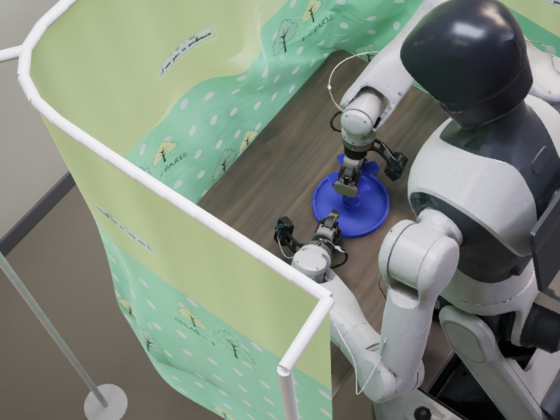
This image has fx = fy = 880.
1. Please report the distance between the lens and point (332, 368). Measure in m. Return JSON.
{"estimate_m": 2.09}
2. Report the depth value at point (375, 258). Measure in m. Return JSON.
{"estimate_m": 2.23}
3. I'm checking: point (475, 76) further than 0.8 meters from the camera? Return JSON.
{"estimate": true}
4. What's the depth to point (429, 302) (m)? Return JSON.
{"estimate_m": 1.65}
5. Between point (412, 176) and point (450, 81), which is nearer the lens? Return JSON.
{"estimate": "point (450, 81)"}
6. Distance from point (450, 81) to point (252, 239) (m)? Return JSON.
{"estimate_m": 0.91}
